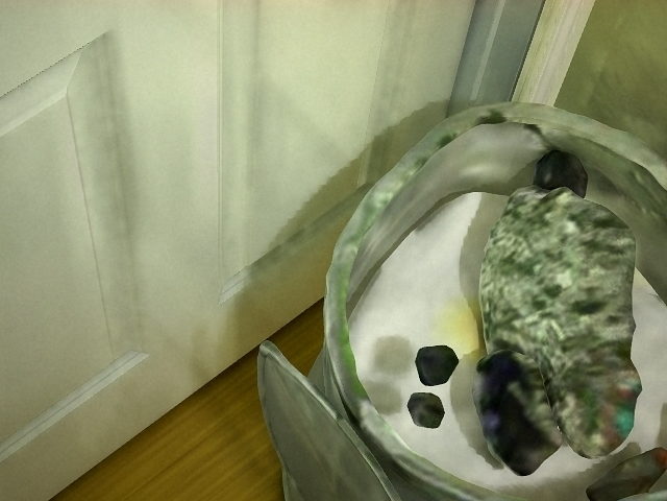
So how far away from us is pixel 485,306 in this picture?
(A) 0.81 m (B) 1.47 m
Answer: (B)
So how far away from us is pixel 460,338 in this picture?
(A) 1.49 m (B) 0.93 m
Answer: (A)
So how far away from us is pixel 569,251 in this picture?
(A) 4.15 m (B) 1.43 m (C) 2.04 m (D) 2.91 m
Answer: (B)
